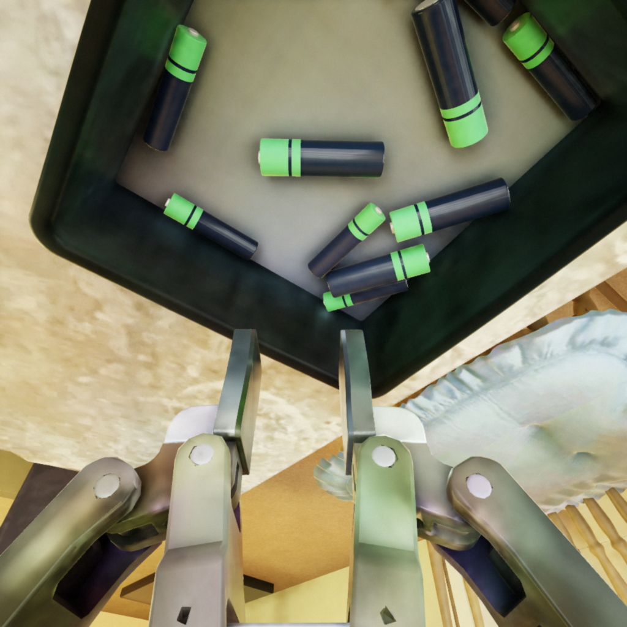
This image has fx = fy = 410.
Where along the depth axis is the spot at pixel (x=223, y=76), counting from the camera? Reply in plain English.
The camera's distance to the spot at pixel (x=223, y=76) comes out to 15.6 centimeters.
Depth of the rocking chair at (x=619, y=586) from the viewer? Reply in plain English.
The camera sees the rocking chair at (x=619, y=586) at a depth of 60.8 centimeters.
Compute the depth difference, the spot at pixel (x=352, y=301) minus the battery at (x=336, y=154). Reply in plain English.
Taking the battery at (x=336, y=154) as the reference, the spot at pixel (x=352, y=301) is farther away by 5.3 centimeters.
The battery at (x=336, y=154) from the rocking chair at (x=619, y=586), distance? Reply in plain English.
The segment joining the battery at (x=336, y=154) and the rocking chair at (x=619, y=586) has a length of 77.9 centimeters.
Distance from the spot at pixel (x=352, y=301) to the spot at pixel (x=380, y=591)? Reply in plain English.
Taking depth into account, the spot at pixel (x=380, y=591) and the spot at pixel (x=352, y=301) are 15.6 centimeters apart.
